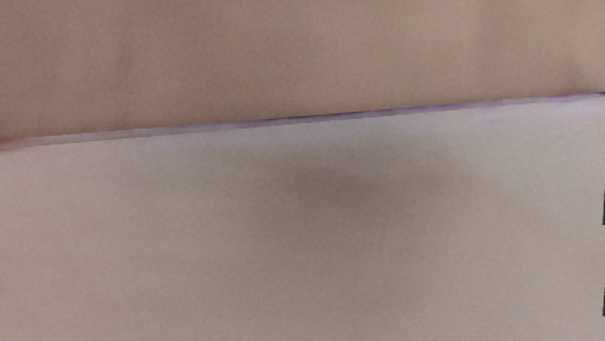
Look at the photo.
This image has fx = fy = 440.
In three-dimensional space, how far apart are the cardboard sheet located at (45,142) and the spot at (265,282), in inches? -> 4.3
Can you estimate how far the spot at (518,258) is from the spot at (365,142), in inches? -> 3.6
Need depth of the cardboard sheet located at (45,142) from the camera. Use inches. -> 7.5
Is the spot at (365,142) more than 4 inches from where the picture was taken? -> yep
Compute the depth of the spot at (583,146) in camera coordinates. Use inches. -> 8.8
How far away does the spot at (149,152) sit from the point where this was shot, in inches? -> 7.6
